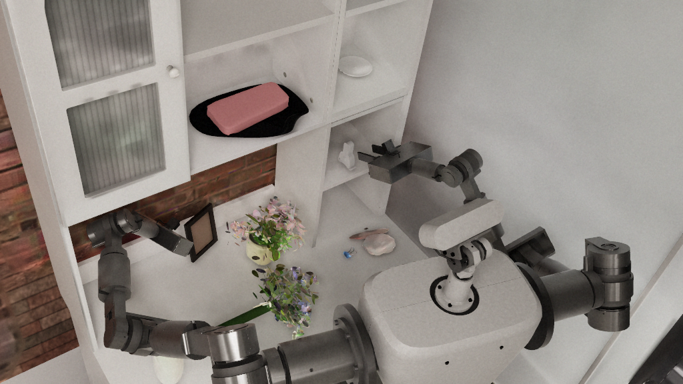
The pink rectangular block located at (243,107) lies at roughly 1.74 meters from the camera.
As far as I can tell, the white cabinet door located at (136,116) is 1.40 meters from the camera.
The depth of the black flat slab located at (293,113) is 1.80 meters.
The distance from the white cabinet door located at (136,116) to the black flat slab located at (293,113) is 0.50 meters.
Seen from the camera, the white lumpy disc located at (379,242) lies at a depth of 2.20 meters.
Looking at the point at (40,21) and the point at (108,231), the camera sits closer to the point at (40,21).
